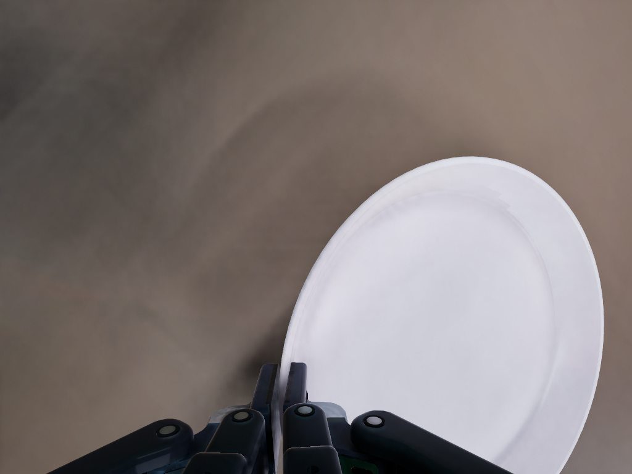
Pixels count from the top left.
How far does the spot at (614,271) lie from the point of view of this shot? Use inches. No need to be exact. Roughly 11 in.
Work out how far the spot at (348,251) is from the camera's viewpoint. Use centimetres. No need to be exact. Roughly 18 cm.
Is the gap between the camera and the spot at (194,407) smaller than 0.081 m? No.
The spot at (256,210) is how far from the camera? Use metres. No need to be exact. Roughly 0.20 m.
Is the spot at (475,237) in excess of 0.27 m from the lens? No.
